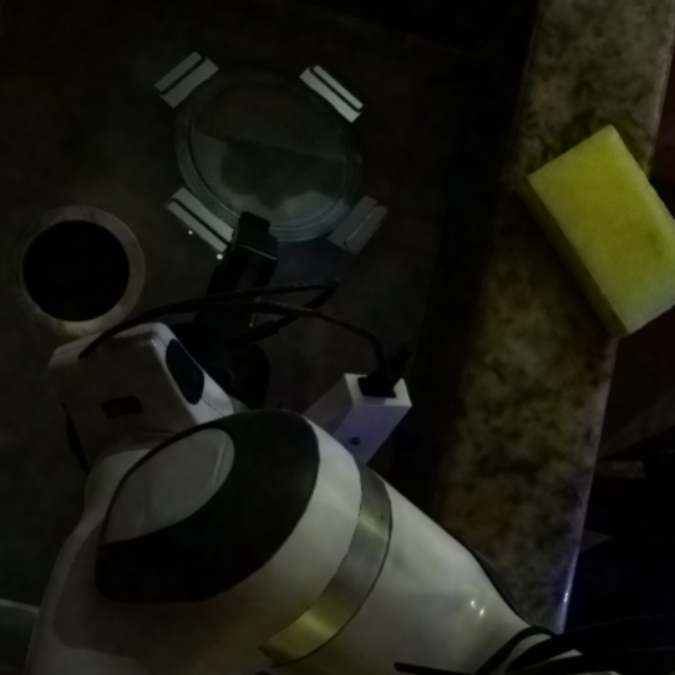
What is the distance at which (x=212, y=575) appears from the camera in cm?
28.5

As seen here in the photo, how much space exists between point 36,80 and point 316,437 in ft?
1.545

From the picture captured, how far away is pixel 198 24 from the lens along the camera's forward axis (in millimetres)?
665

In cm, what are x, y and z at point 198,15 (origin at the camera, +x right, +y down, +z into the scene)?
(-11.4, -26.3, 66.6)

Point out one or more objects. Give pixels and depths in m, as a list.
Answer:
- yellow sponge [628, 255]: 0.490 m

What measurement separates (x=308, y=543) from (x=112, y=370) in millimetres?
148

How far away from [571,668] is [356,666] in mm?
145

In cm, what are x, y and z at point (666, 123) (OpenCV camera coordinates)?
(28.1, -18.2, 69.3)

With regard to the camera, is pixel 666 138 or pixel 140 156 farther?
pixel 666 138

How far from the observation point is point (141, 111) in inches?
25.61

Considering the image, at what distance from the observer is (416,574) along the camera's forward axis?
324 mm

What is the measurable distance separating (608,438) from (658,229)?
95.9 centimetres

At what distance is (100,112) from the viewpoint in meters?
0.646

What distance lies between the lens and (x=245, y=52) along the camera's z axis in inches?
26.26

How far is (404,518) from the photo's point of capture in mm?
333

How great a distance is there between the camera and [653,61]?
20.98 inches

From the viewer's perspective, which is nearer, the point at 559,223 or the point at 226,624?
the point at 226,624

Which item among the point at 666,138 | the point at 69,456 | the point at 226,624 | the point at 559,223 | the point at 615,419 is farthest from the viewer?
the point at 615,419
